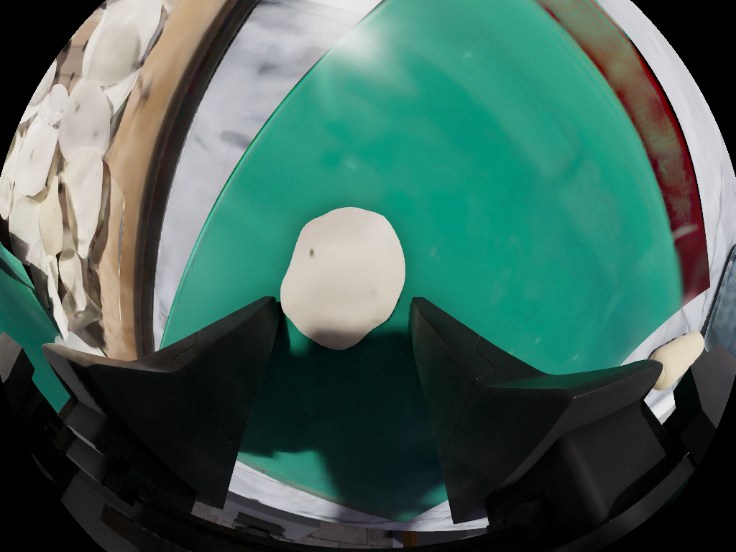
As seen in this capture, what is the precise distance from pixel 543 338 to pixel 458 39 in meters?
0.136

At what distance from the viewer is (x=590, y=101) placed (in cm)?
6.1

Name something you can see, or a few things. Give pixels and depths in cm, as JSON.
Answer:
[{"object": "thin off-white disc", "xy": [324, 277], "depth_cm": 8.5}]

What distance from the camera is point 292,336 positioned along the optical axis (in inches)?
4.22

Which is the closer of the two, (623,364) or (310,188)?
(310,188)

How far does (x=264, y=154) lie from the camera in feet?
0.271

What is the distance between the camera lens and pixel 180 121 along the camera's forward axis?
77 millimetres

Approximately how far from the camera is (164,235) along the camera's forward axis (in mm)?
94

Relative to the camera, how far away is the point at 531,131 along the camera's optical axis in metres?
0.076

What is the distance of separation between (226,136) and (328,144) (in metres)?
0.042

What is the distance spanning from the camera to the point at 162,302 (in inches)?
4.14

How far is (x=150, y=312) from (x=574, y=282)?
217 millimetres

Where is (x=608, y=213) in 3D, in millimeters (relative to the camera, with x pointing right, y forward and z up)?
(111, 82, 29)

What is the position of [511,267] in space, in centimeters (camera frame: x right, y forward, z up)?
(5.8, 9.6, 0.3)

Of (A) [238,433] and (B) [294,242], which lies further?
(B) [294,242]

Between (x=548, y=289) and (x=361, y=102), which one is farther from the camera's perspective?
(x=548, y=289)

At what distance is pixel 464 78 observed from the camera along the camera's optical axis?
0.071 meters

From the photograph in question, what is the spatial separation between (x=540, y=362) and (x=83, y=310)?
249 millimetres
